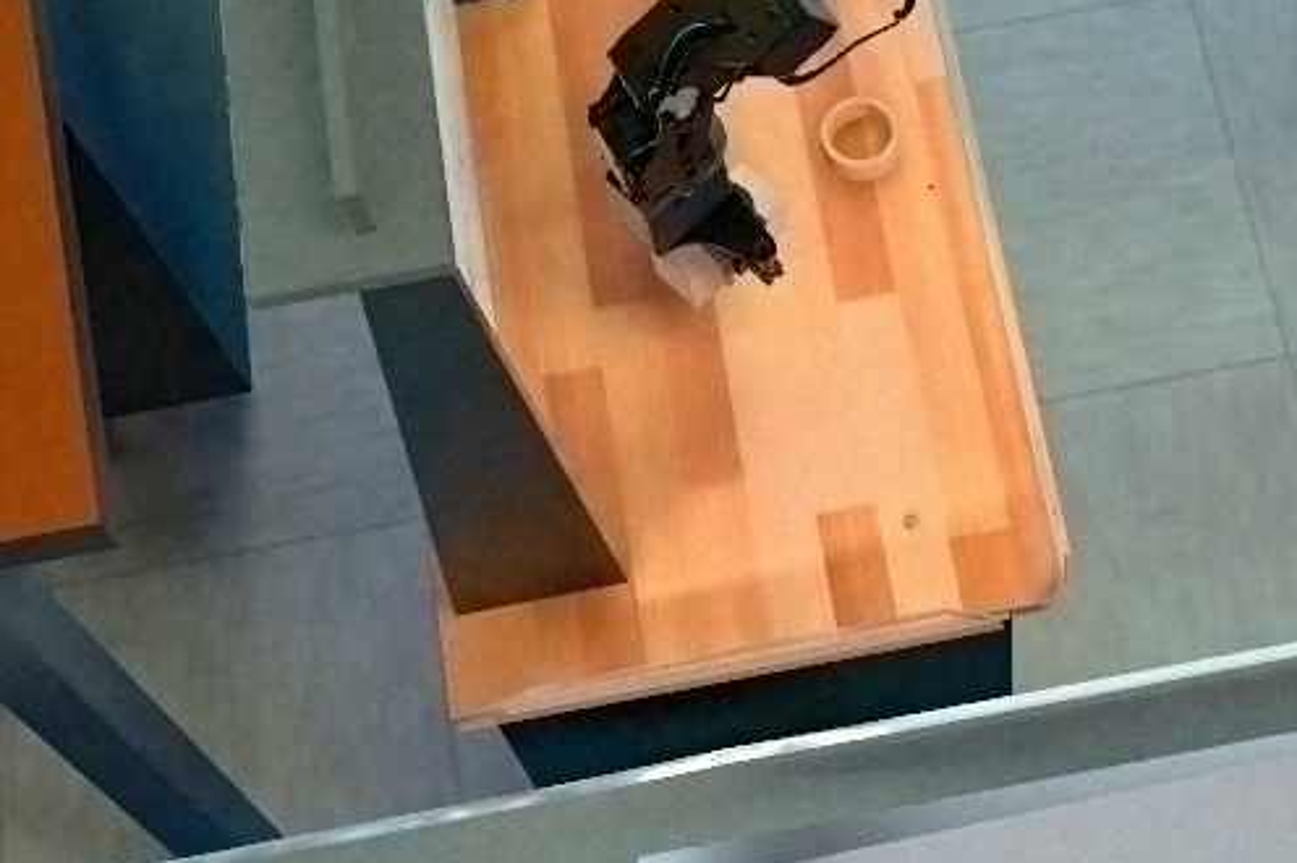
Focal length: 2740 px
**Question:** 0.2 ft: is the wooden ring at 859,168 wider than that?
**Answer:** No

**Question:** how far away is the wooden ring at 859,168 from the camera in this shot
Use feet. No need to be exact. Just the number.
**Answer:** 5

